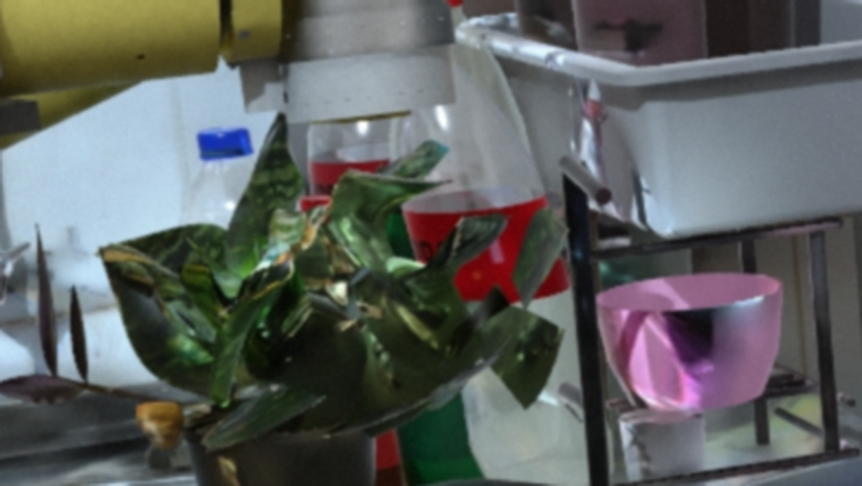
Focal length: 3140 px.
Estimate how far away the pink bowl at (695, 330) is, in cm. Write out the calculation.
Physical span ~ 12.4 cm
Opposite edges: (604, 348), (780, 336)
Span in pixels = sqrt((780 - 604)**2 + (348 - 336)**2) = 176 px
Depth = focal length * physical span / span in pixels = 3140 * 12.4 / 176 = 221.2 cm
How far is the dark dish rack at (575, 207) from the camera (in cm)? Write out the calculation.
Physical span ~ 18.3 cm
Opposite edges: (576, 332), (830, 315)
Span in pixels = sqrt((830 - 576)**2 + (332 - 315)**2) = 255 px
Depth = focal length * physical span / span in pixels = 3140 * 18.3 / 255 = 225.3 cm
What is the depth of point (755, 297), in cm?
227.6
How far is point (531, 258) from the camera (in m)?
2.097
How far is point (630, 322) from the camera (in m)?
2.186
